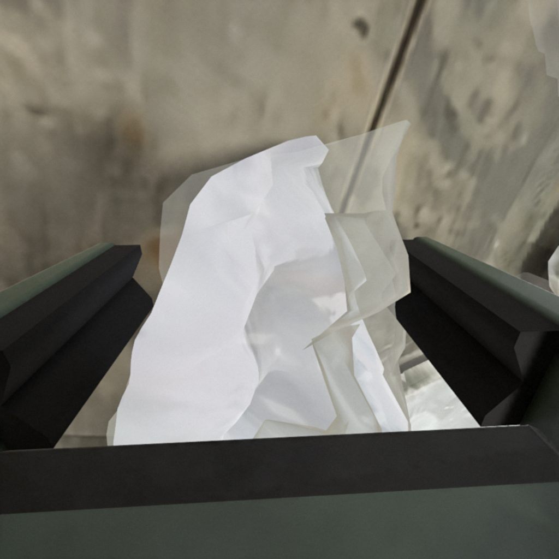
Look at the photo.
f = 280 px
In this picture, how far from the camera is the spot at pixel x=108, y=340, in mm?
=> Close to 69 mm.
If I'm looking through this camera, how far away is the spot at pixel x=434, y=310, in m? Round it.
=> That's 0.07 m.
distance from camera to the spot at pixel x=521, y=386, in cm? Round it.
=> I'd say 5 cm.
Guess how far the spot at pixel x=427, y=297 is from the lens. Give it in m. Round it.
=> 0.08 m, roughly.
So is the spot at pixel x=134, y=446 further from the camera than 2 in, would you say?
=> no
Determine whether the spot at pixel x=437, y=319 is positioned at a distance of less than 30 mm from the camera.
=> no
